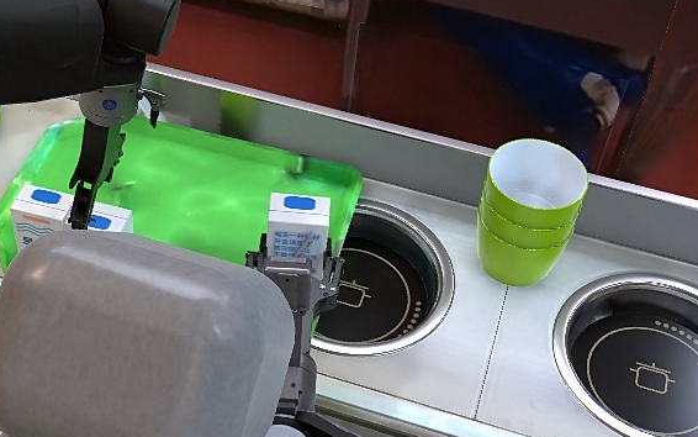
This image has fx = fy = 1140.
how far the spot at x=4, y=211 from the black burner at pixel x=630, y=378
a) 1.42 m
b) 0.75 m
b) 0.75 m
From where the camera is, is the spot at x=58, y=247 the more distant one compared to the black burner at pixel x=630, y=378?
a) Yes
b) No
b) No
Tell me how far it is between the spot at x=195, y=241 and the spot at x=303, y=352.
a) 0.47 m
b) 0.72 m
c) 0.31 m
c) 0.31 m
